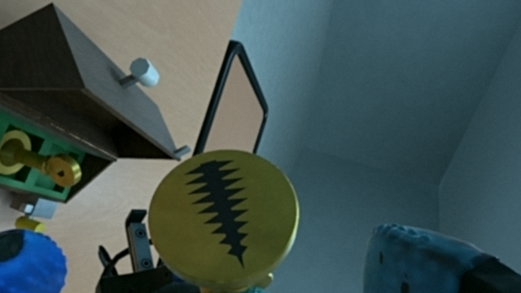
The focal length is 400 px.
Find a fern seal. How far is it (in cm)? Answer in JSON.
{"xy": [206, 238], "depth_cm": 10.1}
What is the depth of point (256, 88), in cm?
102.0
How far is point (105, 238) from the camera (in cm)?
55.2
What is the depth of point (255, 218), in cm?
10.4
